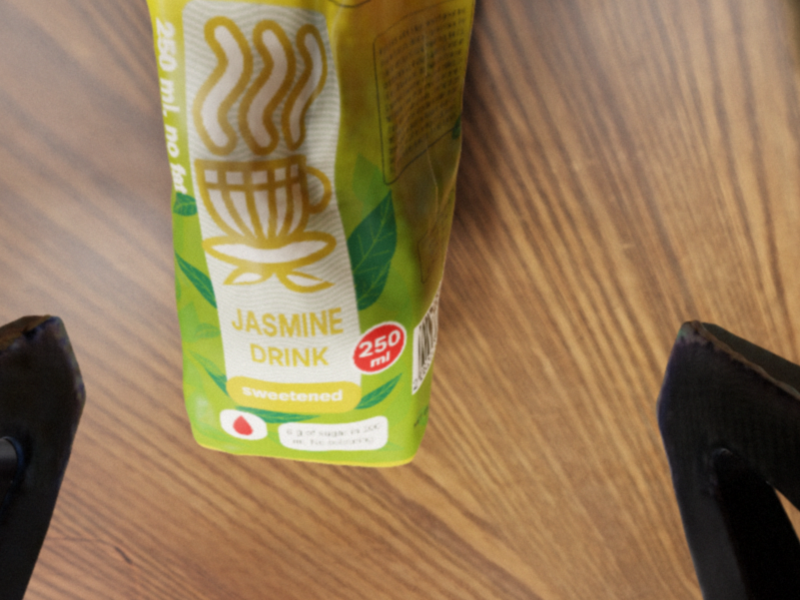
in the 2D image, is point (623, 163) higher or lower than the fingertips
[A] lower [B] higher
[B]
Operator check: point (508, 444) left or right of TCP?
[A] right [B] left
[A]
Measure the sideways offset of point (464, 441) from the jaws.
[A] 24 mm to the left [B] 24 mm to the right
[B]
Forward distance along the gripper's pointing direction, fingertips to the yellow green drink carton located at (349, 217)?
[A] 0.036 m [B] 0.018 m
[A]
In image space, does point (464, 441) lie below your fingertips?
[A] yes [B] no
[A]
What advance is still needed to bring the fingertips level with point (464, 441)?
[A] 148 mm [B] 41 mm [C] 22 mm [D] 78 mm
[D]
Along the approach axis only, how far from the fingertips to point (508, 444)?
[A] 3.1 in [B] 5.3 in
[A]
